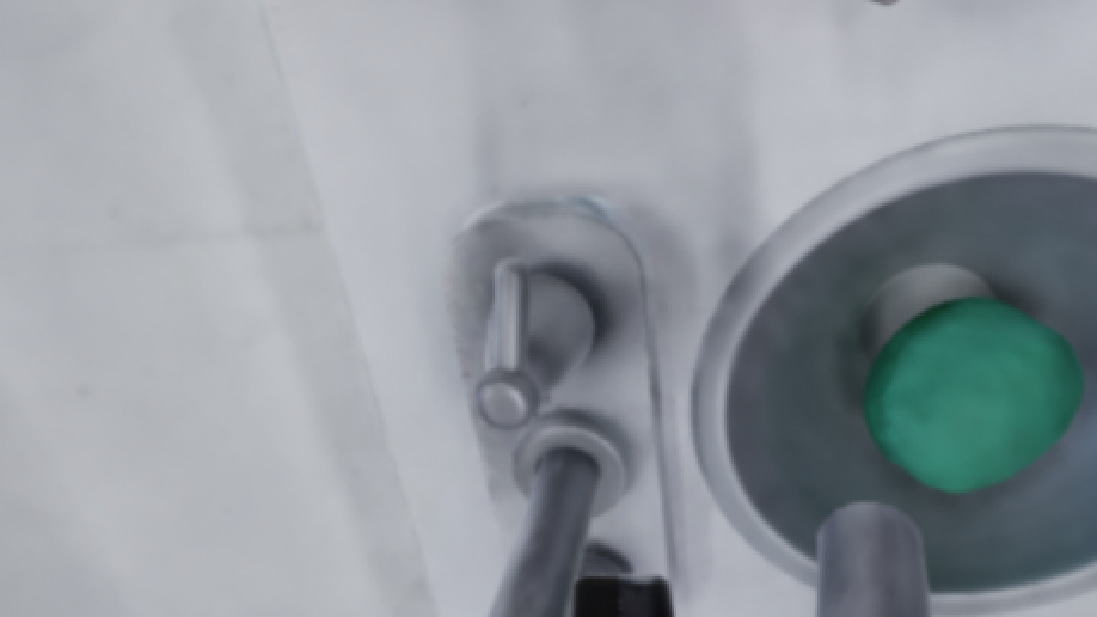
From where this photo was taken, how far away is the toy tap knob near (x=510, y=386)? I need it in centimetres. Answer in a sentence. The distance from the camera to the toy tap knob near (x=510, y=386) is 17.8 centimetres.
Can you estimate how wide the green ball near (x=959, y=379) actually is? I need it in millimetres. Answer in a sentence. The green ball near (x=959, y=379) measures 61 millimetres across.
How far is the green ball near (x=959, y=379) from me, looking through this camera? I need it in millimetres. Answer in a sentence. The camera is separated from the green ball near (x=959, y=379) by 238 millimetres.
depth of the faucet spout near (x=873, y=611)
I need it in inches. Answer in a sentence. From the viewpoint of this photo, the faucet spout near (x=873, y=611) is 5.0 inches away.
